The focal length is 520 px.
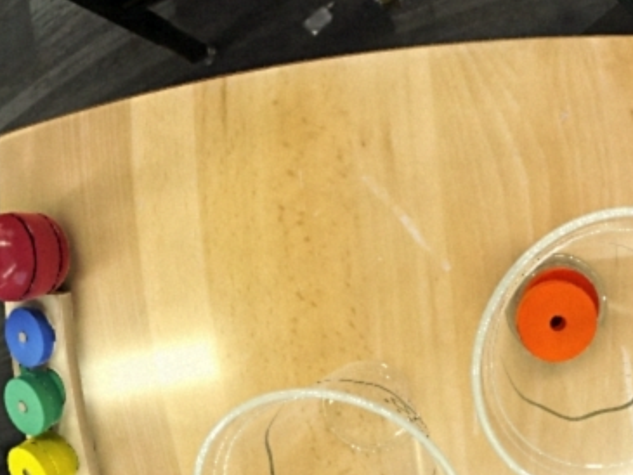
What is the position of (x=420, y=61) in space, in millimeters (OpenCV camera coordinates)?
(49, -87, 243)

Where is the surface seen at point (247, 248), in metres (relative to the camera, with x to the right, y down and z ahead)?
(-0.036, 0.006, 0.269)

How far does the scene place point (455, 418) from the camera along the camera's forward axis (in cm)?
24.6

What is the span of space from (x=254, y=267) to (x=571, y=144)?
171 mm

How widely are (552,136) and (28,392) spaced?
327mm

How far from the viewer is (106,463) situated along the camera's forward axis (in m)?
0.303

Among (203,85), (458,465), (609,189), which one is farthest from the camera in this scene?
(203,85)

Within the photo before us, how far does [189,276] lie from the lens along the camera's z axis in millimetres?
279

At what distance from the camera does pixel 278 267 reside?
0.871 ft

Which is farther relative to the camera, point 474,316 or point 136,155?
point 136,155

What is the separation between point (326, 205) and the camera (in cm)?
25.8

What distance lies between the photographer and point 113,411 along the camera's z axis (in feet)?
0.978

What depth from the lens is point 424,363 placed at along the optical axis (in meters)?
0.249

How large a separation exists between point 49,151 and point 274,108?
6.12 inches

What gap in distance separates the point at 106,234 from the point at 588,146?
10.52 inches

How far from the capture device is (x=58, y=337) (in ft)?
0.958

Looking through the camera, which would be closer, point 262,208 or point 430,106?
point 430,106
